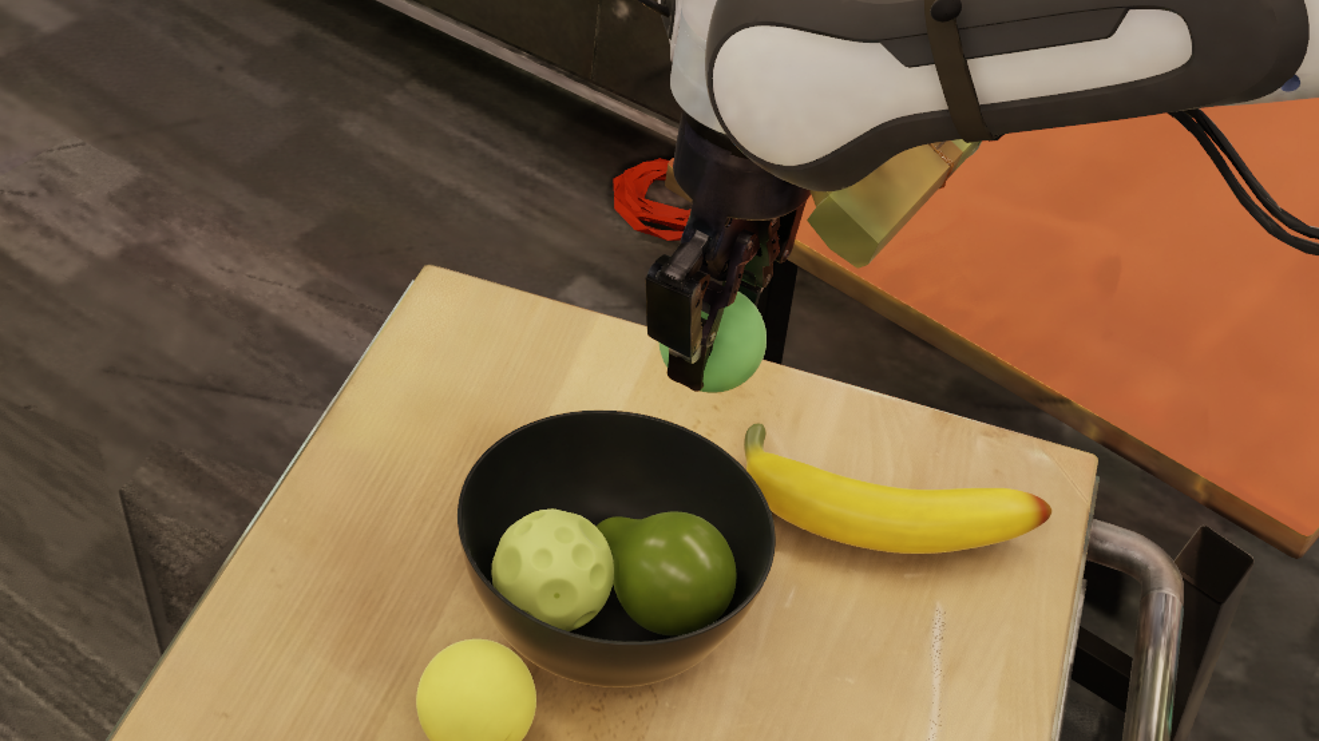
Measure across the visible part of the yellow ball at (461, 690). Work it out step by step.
Physical size ≈ 5.8 cm
Endpoints: (417, 690), (534, 690)
Size in pixels = 534 − 417 = 117 px
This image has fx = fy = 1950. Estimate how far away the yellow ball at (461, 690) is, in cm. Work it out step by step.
Distance = focal length × physical size / size in pixels = 1950 × 5.8 / 117 = 96.7 cm
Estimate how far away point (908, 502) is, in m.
1.103
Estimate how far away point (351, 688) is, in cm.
101.4
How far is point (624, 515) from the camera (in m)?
1.116
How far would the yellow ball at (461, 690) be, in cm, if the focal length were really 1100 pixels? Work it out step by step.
Distance = focal length × physical size / size in pixels = 1100 × 5.8 / 117 = 54.5 cm
